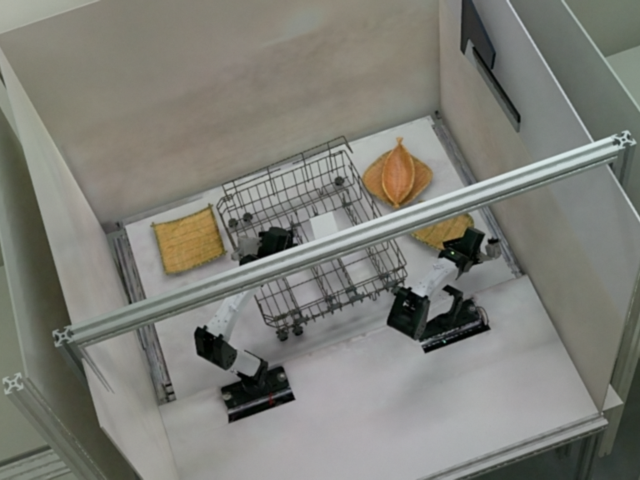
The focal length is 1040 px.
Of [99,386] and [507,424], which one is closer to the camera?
[99,386]

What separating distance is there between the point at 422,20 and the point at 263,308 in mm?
1036

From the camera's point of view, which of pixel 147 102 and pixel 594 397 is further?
pixel 147 102

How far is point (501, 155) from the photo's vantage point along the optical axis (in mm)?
3091

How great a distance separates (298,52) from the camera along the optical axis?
10.520 feet

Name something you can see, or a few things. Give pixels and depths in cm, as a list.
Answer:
- wire dish rack [232,224]: 342.6 cm
- orange leaf shaped plate [401,162]: 349.3 cm
- yellow woven square plate [192,242]: 343.7 cm

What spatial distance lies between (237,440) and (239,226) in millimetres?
763

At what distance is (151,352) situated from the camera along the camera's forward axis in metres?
3.26

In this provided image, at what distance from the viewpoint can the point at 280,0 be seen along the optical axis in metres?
3.02

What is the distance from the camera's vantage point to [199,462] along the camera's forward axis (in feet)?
9.88

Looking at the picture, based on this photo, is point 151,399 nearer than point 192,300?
No

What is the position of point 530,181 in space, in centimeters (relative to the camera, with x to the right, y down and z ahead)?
(44.4, -12.4, 221.2)

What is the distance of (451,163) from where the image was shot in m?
3.50

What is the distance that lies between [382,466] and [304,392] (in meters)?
0.33

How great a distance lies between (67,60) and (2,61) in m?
0.23

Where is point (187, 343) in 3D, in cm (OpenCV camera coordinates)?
(-41.3, 32.4, 323.5)

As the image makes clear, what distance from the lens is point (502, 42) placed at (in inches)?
107.91

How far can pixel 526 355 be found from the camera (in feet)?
10.09
